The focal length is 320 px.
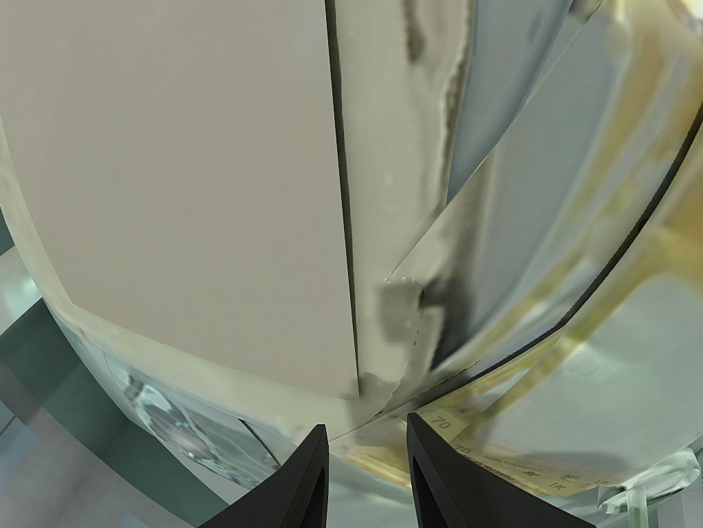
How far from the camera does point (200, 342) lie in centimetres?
24.4

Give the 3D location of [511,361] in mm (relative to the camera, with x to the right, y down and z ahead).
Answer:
(87, 53, 157)

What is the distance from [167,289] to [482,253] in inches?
8.48

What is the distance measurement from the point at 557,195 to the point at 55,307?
2.311 feet

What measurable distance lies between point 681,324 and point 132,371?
2.039 feet

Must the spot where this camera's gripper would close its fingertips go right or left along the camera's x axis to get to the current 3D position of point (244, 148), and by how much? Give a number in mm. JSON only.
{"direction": "left", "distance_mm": 54}

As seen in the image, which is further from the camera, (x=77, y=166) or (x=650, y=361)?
(x=77, y=166)

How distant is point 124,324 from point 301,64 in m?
0.324

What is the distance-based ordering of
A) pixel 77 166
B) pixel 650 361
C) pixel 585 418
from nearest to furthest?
pixel 650 361, pixel 585 418, pixel 77 166

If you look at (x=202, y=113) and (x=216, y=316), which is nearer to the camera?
(x=202, y=113)

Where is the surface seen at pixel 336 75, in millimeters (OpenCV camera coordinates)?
(-7, -81, 123)

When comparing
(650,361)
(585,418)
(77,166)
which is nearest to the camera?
(650,361)

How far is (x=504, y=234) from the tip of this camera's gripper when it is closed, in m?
0.099

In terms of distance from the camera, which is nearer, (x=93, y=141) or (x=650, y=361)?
(x=650, y=361)

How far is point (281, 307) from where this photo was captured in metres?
0.186

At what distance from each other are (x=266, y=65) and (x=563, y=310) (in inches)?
7.11

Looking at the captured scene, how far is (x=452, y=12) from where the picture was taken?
9.8 centimetres

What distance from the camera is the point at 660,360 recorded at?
11.2 cm

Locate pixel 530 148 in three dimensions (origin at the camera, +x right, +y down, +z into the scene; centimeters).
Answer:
(7.1, -4.6, 11.0)

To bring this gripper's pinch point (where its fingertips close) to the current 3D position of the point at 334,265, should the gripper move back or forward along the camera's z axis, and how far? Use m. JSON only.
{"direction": "forward", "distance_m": 0.054}

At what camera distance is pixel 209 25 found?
106mm

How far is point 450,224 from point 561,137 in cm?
6.2

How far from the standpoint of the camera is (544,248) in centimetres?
12.9

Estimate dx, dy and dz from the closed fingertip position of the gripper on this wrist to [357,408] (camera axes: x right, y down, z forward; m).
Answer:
(-0.001, 0.054, 0.133)

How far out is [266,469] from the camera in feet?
1.552

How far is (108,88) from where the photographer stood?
0.447 feet

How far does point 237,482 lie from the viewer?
0.654m
